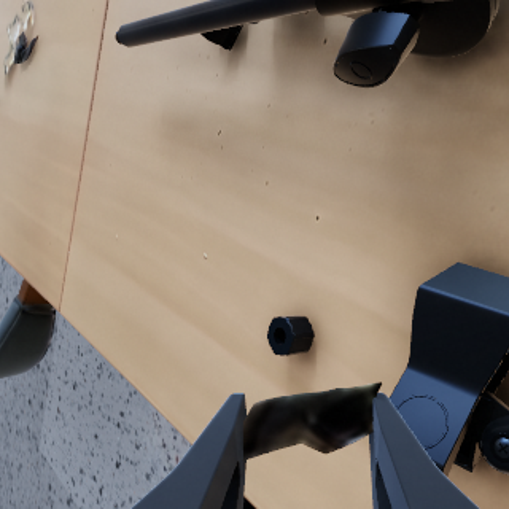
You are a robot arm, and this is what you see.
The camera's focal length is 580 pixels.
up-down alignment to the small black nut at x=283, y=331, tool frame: Down: 0.095 m.
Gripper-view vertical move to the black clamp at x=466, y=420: Down.
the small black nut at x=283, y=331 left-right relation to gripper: Left.
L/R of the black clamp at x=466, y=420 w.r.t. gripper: Right.
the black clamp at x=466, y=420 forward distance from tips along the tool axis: 0.047 m.
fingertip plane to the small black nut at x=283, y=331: 0.148 m.
